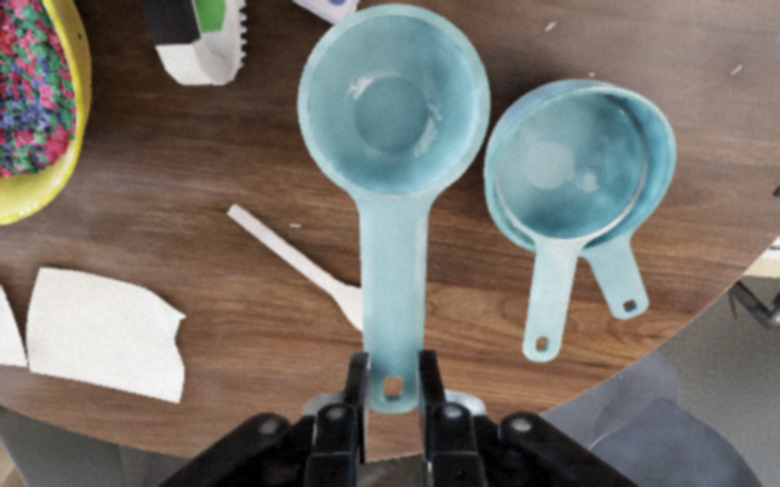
The Euclidean distance from the gripper fingertips to the yellow bowl at (14,197) is 23 cm.
The distance separating the white paper at (113,318) from the fingertips is 28 cm.
